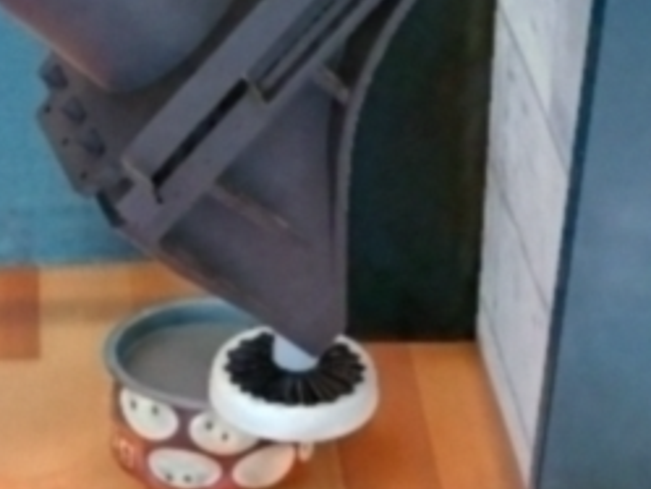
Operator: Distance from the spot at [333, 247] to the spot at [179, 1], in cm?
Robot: around 9.5 cm
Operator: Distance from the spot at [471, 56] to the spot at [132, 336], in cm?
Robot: around 13.5 cm
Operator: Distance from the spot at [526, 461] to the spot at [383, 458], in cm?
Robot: around 4.5 cm
